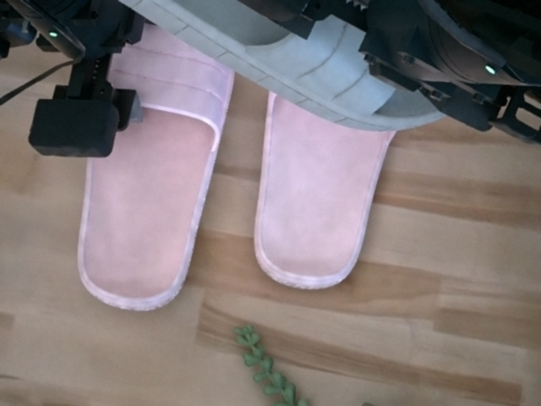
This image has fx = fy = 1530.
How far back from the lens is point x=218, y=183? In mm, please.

1120 mm.

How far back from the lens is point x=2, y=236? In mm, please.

1098 mm.

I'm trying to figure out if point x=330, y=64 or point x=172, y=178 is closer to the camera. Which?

Point x=330, y=64.

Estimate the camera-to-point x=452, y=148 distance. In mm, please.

1138 mm.

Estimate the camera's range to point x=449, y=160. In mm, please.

1135 mm.

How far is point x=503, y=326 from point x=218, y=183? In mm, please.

231 mm.

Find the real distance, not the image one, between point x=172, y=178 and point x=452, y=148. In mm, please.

218 mm.

